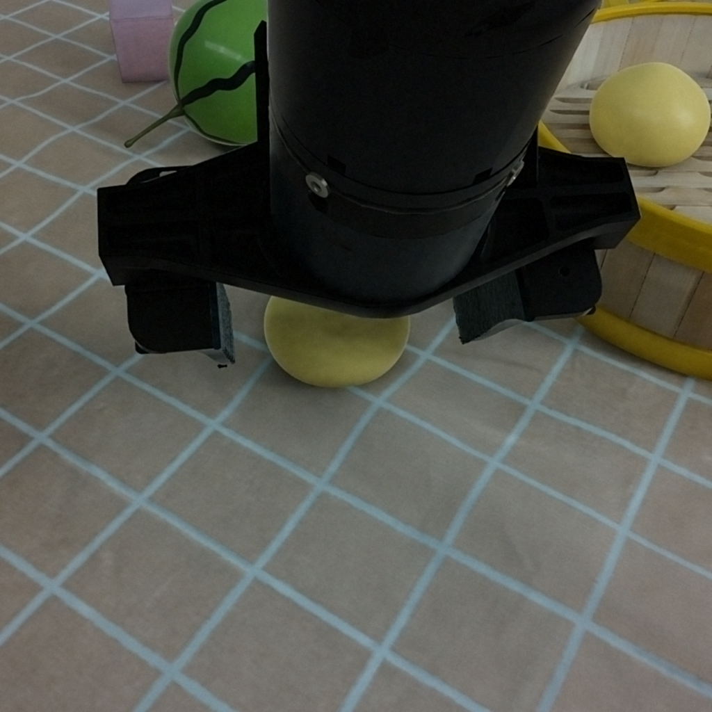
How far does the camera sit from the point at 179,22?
1.255ft

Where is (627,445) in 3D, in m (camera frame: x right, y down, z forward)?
(0.100, 0.033, 0.292)

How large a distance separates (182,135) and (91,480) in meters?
0.225

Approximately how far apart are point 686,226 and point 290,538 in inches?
6.93

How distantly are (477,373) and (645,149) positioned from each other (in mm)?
141

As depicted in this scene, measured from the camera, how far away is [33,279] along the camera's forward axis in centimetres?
34.4

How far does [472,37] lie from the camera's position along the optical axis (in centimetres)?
11.3

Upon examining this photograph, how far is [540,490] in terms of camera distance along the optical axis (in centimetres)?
27.0

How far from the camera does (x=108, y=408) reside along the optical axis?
11.62 inches

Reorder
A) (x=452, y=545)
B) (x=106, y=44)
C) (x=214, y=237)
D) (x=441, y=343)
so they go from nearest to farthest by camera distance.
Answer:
(x=214, y=237), (x=452, y=545), (x=441, y=343), (x=106, y=44)

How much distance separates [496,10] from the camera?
0.109 metres

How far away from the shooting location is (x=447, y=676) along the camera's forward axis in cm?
23.1

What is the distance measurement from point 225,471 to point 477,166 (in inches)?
6.53

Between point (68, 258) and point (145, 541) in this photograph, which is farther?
point (68, 258)

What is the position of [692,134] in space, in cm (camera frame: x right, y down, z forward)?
(15.4, -10.1, 36.1)

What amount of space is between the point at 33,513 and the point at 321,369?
0.110 m

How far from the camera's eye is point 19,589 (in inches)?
9.57

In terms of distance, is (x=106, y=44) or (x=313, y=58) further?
(x=106, y=44)

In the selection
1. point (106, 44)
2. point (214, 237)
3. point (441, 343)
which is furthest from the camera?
point (106, 44)

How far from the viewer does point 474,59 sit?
11.7 centimetres

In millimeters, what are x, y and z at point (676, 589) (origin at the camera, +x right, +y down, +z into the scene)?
(100, 73, 246)

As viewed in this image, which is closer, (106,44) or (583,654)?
(583,654)

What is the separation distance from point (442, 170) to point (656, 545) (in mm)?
171
